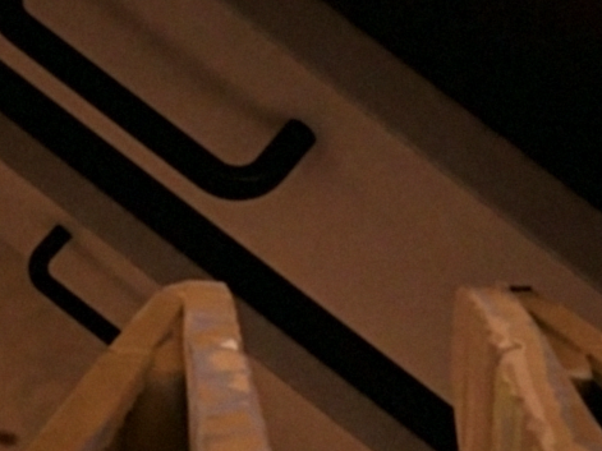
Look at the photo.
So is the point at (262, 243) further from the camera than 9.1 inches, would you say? Yep.
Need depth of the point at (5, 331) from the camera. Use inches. Its depth is about 27 inches.
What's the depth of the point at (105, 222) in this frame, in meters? It's about 0.49 meters away.
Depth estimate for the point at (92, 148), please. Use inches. 25 inches, roughly.
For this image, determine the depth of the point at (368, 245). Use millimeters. 316 millimeters from the camera.
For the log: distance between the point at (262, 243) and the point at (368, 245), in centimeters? Estimated: 6 centimeters.
